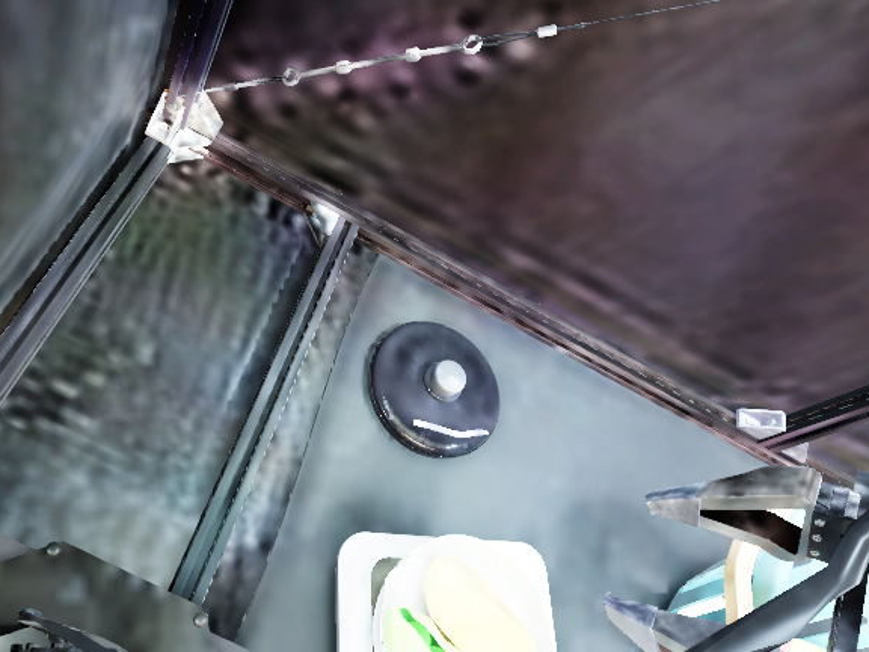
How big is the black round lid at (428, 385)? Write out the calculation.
True span ≈ 11.2 cm
Opposite edges: (381, 338), (485, 442)
Span in the image = √((485 − 381)² + (442 − 338)²) = 147 px
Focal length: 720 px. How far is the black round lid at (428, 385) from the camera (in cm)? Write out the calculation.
Depth = focal length × true span ÷ span in the image = 720 × 11.2 ÷ 147 = 54.9 cm
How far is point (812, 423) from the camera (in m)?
0.602
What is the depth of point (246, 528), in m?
0.468
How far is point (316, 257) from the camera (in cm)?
58.3
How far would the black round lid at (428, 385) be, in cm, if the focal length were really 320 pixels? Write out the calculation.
Depth = focal length × true span ÷ span in the image = 320 × 11.2 ÷ 147 = 24.4 cm
